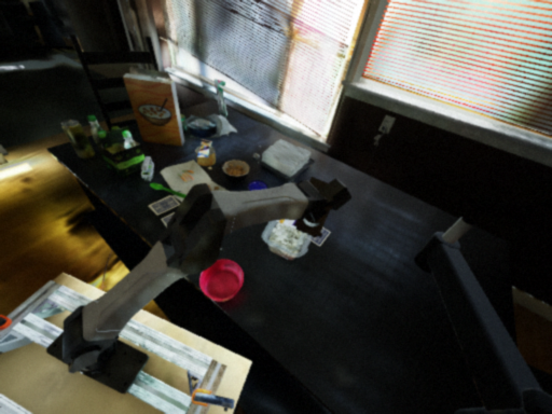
The distance between the lens and the pink bowl near (212, 283) is 65.7 cm.
Of the cereal box near (159, 108) and the chair near (107, 58), the shallower in depth is the cereal box.
The nearer to the camera, of the spot at pixel (19, 299) and the spot at pixel (526, 278), is the spot at pixel (19, 299).
Between the cereal box near (159, 108) and the pink bowl near (212, 283), the distance is 81.7 cm.
Relative to the camera, the spot at pixel (404, 130) sits at a depth of 143.8 cm.
In this image, the depth of the spot at pixel (65, 315) is roughly 56.4 cm.
The spot at pixel (240, 376) has a depth from the camera of 52.4 cm.
